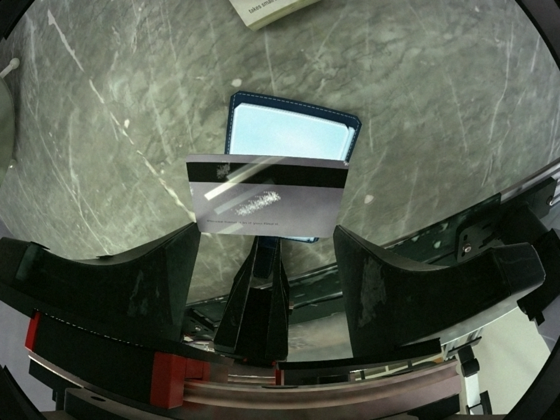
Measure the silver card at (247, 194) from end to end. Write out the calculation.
True span ≈ 8.6 cm
Edge pixels: (190, 192), (341, 198)
Span in the image = √((341 - 190)² + (198 - 192)²) = 151 px
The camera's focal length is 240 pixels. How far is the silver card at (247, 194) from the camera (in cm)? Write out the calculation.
Distance from the camera = focal length × true span / span in the image = 240 × 8.6 / 151 = 13.7 cm
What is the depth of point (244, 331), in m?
0.225
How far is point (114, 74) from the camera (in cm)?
15.4
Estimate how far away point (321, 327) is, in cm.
38.5
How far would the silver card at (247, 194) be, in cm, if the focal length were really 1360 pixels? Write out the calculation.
Distance from the camera = focal length × true span / span in the image = 1360 × 8.6 / 151 = 77.5 cm
